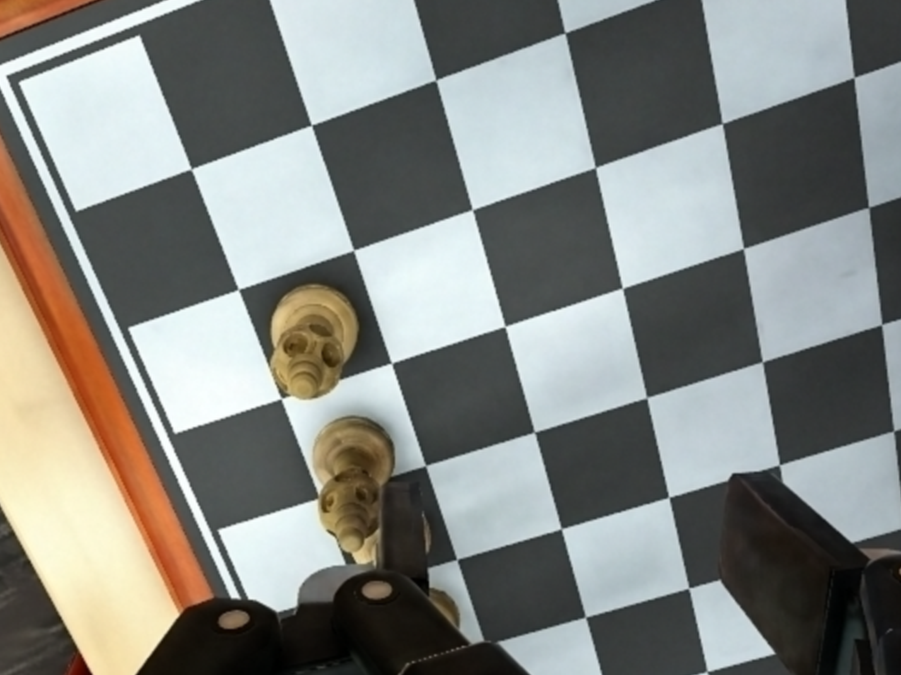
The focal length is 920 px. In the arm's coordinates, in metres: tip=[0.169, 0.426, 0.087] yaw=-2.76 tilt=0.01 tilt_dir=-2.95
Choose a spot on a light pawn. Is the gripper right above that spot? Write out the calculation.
Light pawn: at (303, 366)
Where the gripper would land: (475, 321)
Offset right in the picture ≈ -0.053 m
Offset up in the picture ≈ 0.005 m (as if seen from straight overhead; perspective puts the point's pixel below the landing spot)
Picture right, in the arm's axes = (cos(yaw), sin(yaw)) = (cos(-2.76), sin(-2.76)) = (-0.928, -0.372)
Picture up, in the arm's axes = (-sin(yaw), cos(yaw)) = (0.372, -0.928)
Move = offset right × picture right + offset up × picture up = -0.053 × (-0.928, -0.372) + 0.005 × (0.372, -0.928) = (0.051, 0.015) m
New position = tip + move = (0.169, 0.426) + (0.051, 0.015) = (0.220, 0.441) m
Length of the move = √(0.051² + 0.015²) = 0.053 m
Lined up (within 0.02 m)? 0.053 ≥ 0.02, so no
